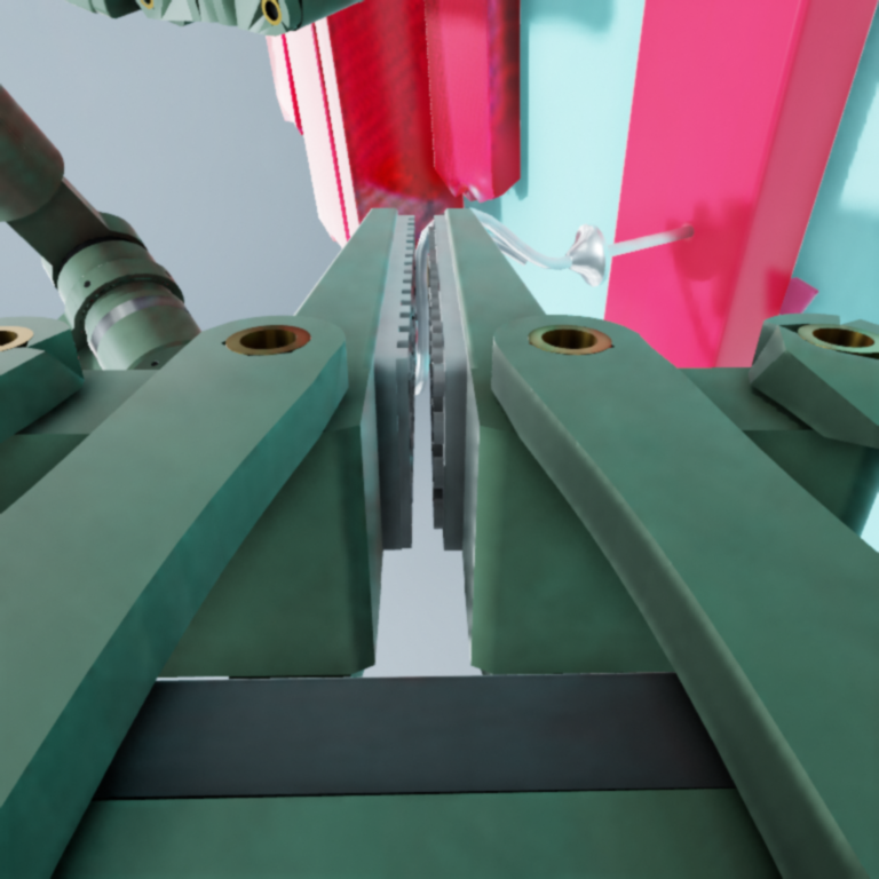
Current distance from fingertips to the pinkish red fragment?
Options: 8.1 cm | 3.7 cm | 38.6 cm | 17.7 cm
8.1 cm
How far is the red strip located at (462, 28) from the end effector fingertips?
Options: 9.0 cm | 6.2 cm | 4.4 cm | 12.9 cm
12.9 cm
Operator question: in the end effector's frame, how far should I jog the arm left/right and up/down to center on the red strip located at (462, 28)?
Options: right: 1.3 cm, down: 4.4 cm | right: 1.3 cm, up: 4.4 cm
right: 1.3 cm, up: 4.4 cm
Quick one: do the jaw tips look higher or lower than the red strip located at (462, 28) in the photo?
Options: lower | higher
lower
